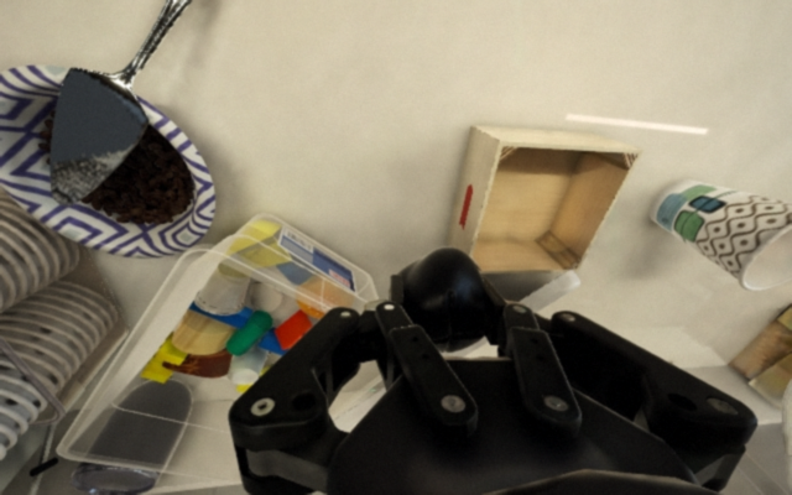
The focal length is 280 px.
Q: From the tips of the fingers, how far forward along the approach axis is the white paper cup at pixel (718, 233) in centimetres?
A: 10.7 cm
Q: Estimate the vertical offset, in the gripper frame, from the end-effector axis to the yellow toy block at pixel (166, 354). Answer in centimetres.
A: Down: 15.0 cm
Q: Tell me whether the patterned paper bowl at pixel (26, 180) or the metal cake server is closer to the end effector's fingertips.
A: The metal cake server
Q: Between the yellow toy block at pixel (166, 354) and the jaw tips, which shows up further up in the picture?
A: The jaw tips
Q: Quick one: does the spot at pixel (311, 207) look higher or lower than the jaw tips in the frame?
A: Higher
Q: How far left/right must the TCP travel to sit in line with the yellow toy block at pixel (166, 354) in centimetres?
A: Left: 29.7 cm
